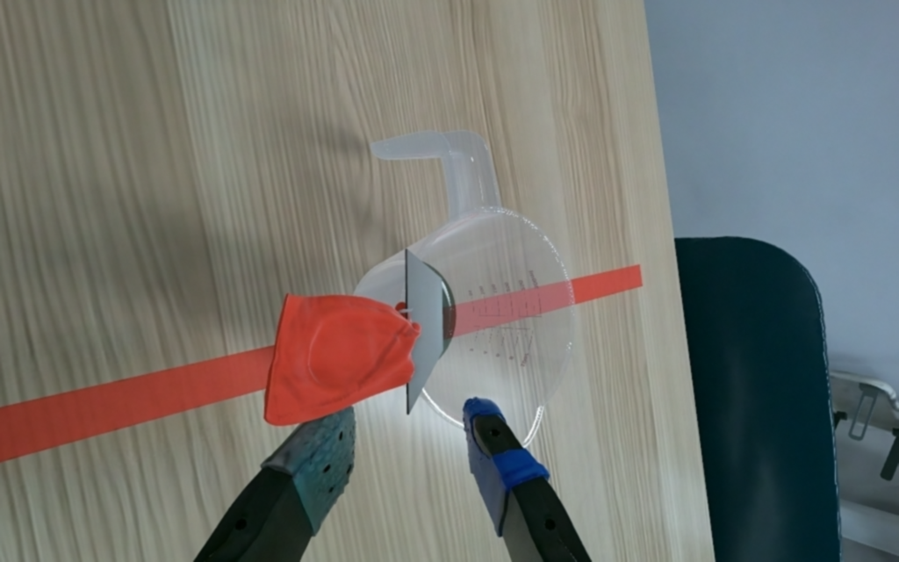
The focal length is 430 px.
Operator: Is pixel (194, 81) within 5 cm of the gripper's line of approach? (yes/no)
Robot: No
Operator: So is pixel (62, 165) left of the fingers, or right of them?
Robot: That's left.
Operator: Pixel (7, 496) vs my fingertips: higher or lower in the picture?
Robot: Pixel (7, 496) is lower in the picture.
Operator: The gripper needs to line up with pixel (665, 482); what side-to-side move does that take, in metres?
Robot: 0.210 m to the right.
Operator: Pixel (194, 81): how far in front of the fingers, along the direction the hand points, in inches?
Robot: 5.4 in forward.
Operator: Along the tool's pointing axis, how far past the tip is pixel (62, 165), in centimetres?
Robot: Approx. 8.7 cm.
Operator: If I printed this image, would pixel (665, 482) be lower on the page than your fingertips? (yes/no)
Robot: Yes.
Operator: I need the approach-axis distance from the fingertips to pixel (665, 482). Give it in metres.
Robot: Looks like 0.088 m.
